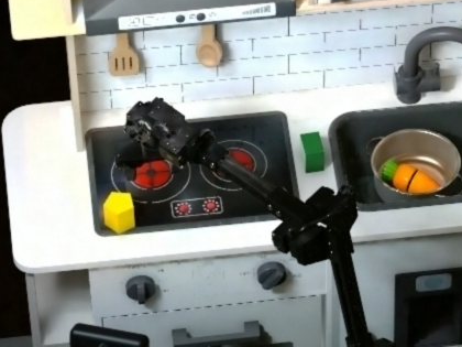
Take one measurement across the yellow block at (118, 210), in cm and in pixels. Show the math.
Real span ≈ 5.4 cm
Endpoints: (117, 192), (120, 233)
Span in pixels = √((120 - 117)² + (233 - 192)²) = 41 px
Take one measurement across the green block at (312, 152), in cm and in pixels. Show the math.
Real span ≈ 5.2 cm
Endpoints: (309, 133), (315, 171)
Span in pixels = √((315 - 309)² + (171 - 133)²) = 38 px
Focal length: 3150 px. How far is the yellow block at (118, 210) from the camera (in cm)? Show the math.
Distance = focal length · real span / span in pixels = 3150 · 5.4 / 41 = 414.9 cm
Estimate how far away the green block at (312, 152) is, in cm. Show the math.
Distance = focal length · real span / span in pixels = 3150 · 5.2 / 38 = 431.1 cm
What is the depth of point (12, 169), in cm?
424.8
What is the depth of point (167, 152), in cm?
393.7
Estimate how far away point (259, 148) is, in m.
4.268
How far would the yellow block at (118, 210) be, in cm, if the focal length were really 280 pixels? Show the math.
Distance = focal length · real span / span in pixels = 280 · 5.4 / 41 = 36.9 cm
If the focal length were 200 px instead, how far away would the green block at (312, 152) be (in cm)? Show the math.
Distance = focal length · real span / span in pixels = 200 · 5.2 / 38 = 27.4 cm
